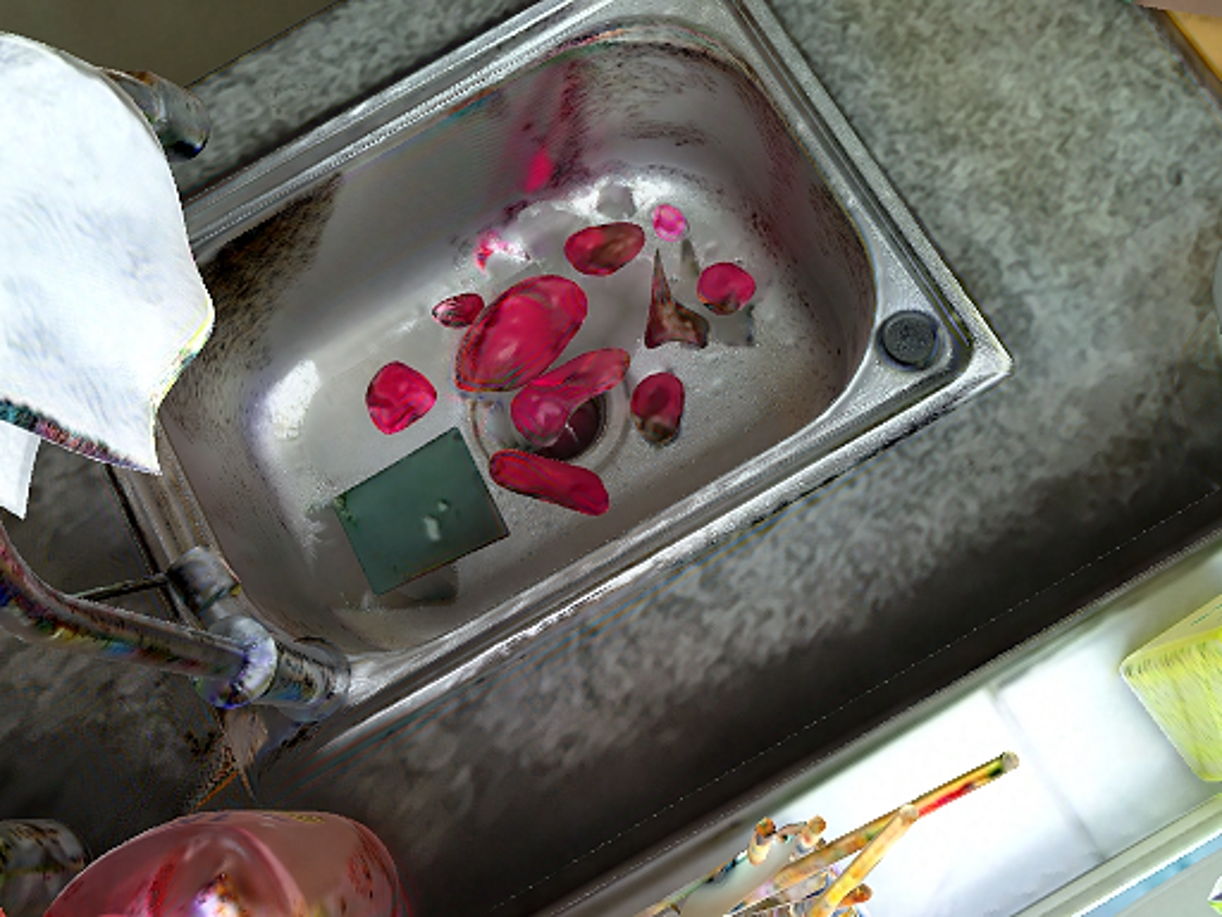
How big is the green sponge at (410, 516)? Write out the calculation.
Actual span: about 10.1 cm
Edges: (351, 546), (484, 480)
Span in pixels = sqrt((484 - 351)^2 + (546 - 480)^2) = 148 px
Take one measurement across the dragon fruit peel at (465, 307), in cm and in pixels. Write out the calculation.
Actual span: about 3.5 cm
Edges: (438, 322), (481, 300)
Span in pixels = sqrt((481 - 438)^2 + (322 - 300)^2) = 48 px
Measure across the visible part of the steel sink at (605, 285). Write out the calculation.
Actual span: about 48.3 cm
Edges: (141, 553), (861, 138)
Span in pixels = sqrt((861 - 141)^2 + (553 - 138)^2) = 831 px
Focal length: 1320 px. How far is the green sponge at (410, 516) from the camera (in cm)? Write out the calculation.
Distance from the camera = focal length * actual span / span in pixels = 1320 * 10.1 / 148 = 90.1 cm
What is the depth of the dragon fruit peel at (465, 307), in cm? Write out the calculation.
Distance from the camera = focal length * actual span / span in pixels = 1320 * 3.5 / 48 = 96.2 cm
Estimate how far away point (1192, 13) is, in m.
0.744
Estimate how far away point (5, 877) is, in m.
0.637
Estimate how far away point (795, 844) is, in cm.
40.6
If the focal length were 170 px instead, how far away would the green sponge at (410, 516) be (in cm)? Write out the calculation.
Distance from the camera = focal length * actual span / span in pixels = 170 * 10.1 / 148 = 11.6 cm
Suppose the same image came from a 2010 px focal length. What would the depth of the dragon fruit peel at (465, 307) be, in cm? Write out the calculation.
Distance from the camera = focal length * actual span / span in pixels = 2010 * 3.5 / 48 = 146.6 cm
